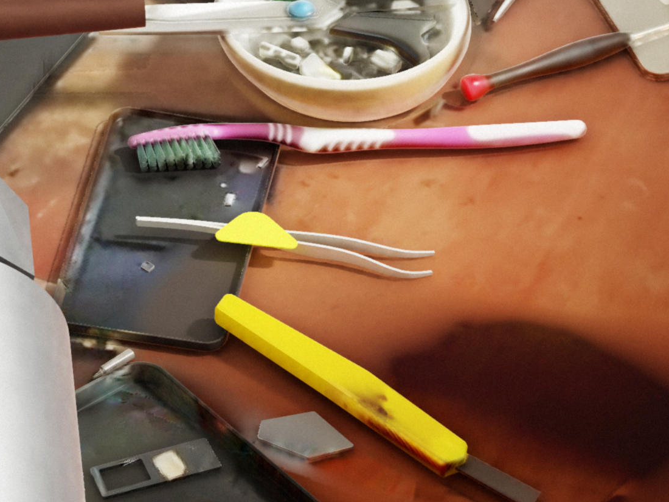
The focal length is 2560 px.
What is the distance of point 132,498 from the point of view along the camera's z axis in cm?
90.9

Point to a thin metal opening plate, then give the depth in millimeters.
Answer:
(314,439), 934 millimeters

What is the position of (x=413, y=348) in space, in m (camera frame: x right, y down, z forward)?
(0.030, 0.037, 0.975)

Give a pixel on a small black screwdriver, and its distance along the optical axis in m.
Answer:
(556, 62), 1.103 m

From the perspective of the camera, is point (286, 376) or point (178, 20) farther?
point (178, 20)

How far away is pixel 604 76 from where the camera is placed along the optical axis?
1110 mm

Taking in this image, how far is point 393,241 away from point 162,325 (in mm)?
104

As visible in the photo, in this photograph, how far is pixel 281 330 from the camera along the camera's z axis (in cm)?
96.1

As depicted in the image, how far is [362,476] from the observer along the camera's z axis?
923mm

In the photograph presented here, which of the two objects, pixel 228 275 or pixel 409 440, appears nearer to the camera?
pixel 409 440

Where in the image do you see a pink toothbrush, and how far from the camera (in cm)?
(542, 132), 106.6 cm

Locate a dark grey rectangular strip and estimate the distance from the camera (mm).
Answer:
[163, 472], 917 mm

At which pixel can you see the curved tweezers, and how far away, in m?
[322,248], 1.007 m

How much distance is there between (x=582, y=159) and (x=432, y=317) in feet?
0.392

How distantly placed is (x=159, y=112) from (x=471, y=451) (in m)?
0.228

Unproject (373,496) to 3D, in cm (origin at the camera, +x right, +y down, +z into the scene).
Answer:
(1.4, 8.8, 91.6)

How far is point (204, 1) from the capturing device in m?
1.148

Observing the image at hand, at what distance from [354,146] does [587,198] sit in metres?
0.097

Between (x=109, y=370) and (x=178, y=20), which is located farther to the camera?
(x=178, y=20)

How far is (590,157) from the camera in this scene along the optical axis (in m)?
1.067

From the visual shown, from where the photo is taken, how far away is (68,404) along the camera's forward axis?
1.441 ft

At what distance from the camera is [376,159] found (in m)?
1.063
